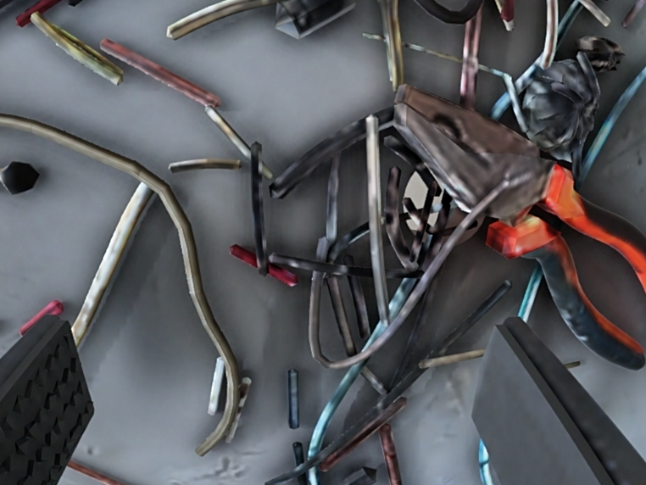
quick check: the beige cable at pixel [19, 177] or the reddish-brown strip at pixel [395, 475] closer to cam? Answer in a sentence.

In the comparison between the beige cable at pixel [19, 177] and the reddish-brown strip at pixel [395, 475], the closer to the camera is the beige cable.

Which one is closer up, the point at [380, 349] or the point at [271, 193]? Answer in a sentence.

Of the point at [380, 349] and the point at [271, 193], the camera is closer to the point at [271, 193].

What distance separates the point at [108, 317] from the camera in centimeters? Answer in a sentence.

Measured from the camera, the point at [108, 317] is 16.2 cm away.

